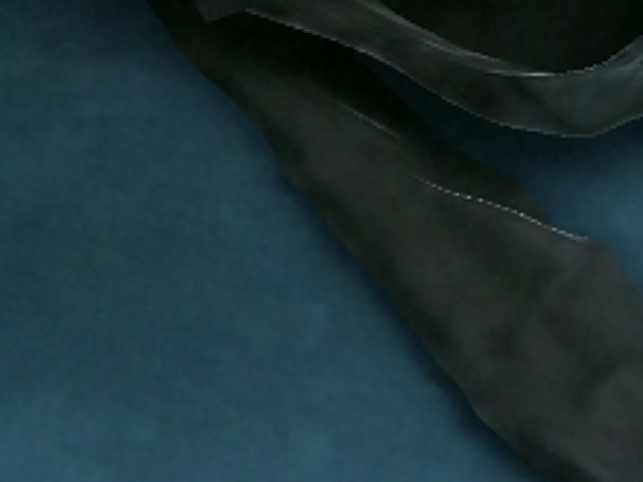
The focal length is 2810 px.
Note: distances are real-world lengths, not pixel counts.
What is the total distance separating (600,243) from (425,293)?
0.043 meters

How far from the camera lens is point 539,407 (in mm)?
637

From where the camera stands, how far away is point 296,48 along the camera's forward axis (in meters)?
0.687

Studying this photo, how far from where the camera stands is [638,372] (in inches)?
25.17

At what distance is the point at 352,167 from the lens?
0.666 meters

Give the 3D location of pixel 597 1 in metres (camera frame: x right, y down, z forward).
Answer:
(0.067, -0.058, 0.689)

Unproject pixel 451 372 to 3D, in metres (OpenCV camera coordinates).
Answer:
(0.030, 0.030, 0.647)

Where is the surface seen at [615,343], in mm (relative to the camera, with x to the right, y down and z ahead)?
(67, 23, 645)

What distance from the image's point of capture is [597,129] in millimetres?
642

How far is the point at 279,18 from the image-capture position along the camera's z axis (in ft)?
2.188

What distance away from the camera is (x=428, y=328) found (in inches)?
25.65

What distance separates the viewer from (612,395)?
63.6 cm

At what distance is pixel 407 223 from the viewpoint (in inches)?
25.92
